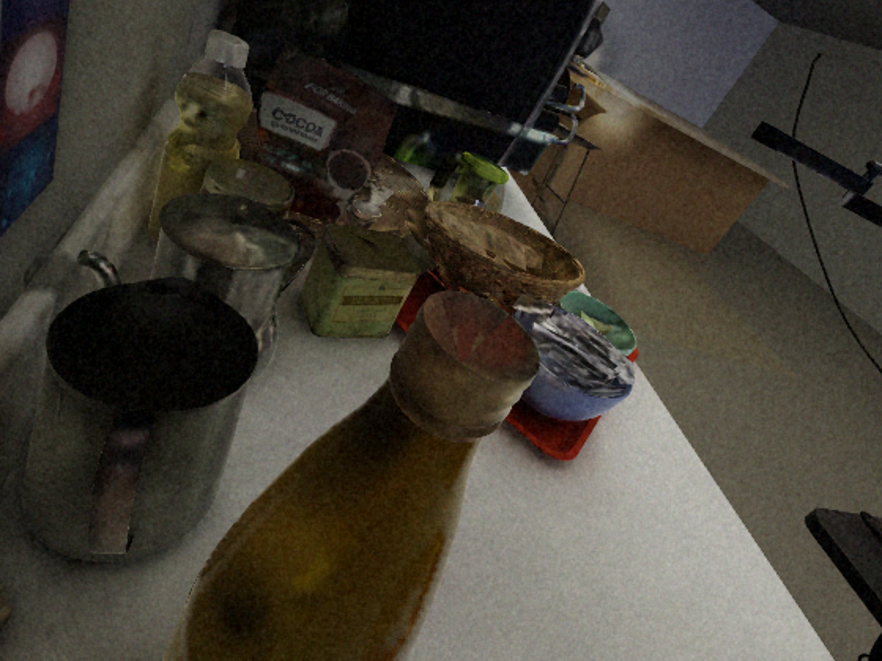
Work out how long the steel pitcher seen at x=166, y=455 is. (Unit: centimetres) Reply in plain English. Answer: The longest visible dimension of the steel pitcher seen at x=166, y=455 is 14.5 cm.
Given the steel pitcher seen at x=166, y=455 and the oil bottle seen at x=207, y=115, return the one farther from the camera. Reply in plain English. Answer: Between the steel pitcher seen at x=166, y=455 and the oil bottle seen at x=207, y=115, the greater distance from the camera belongs to the oil bottle.
